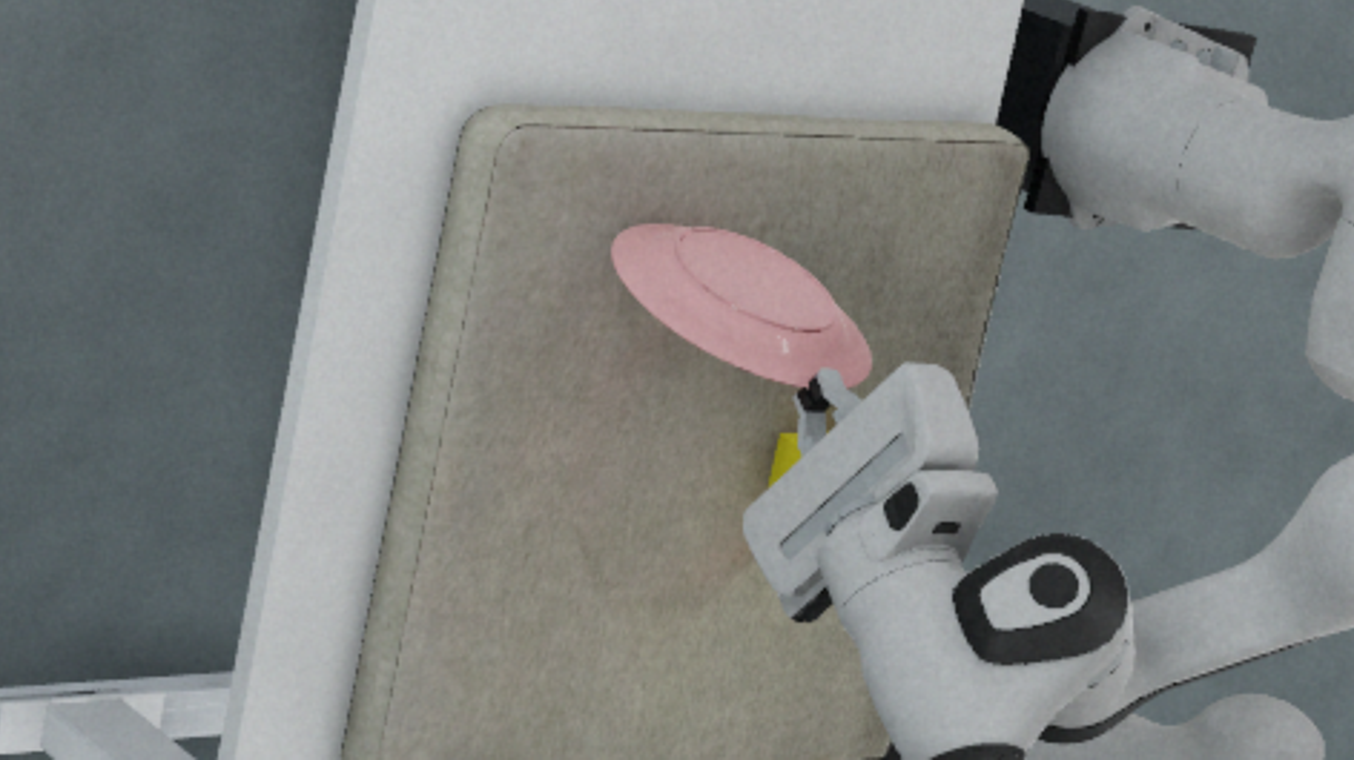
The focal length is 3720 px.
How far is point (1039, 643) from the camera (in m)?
2.358
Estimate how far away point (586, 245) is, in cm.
260.9
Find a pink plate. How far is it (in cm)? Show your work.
Position in the image: (709, 305)
Edges: (615, 238), (871, 366)
Apparent size = sqrt((871 - 615)^2 + (366 - 238)^2) = 286 px
Physical size ≈ 19.9 cm
Distance = focal length * physical size / apparent size = 3720 * 19.9 / 286 = 258.8 cm
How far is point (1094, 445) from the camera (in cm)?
414.5
